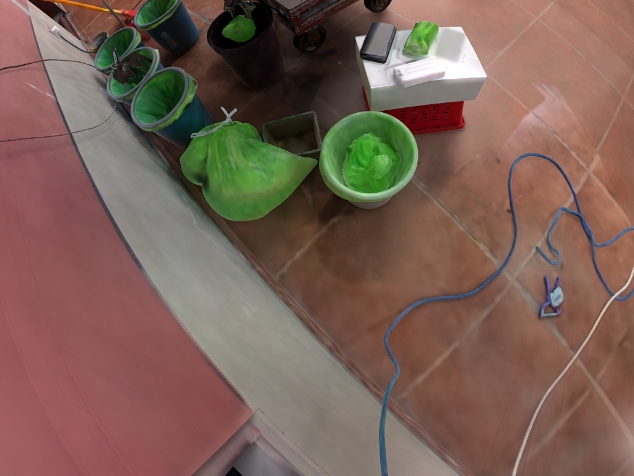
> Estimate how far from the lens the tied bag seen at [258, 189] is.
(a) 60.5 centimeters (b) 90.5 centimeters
b
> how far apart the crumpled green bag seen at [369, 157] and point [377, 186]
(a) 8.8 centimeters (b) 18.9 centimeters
a
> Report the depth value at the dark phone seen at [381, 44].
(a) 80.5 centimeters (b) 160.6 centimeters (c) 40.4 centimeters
a
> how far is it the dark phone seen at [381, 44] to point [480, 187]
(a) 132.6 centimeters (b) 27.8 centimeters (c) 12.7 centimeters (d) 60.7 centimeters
d
